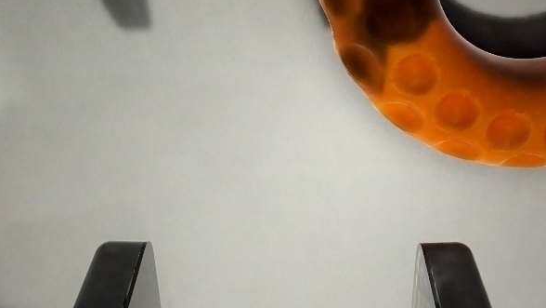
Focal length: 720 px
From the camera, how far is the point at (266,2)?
15.2 cm
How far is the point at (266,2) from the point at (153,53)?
2.7 cm
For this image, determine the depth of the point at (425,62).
13.4 cm
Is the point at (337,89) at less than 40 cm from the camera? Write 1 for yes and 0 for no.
1
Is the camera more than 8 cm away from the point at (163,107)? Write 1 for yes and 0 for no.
1
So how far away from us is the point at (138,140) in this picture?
16.7 cm
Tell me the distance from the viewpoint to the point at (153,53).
15.7 cm
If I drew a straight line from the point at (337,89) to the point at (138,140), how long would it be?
4.7 cm
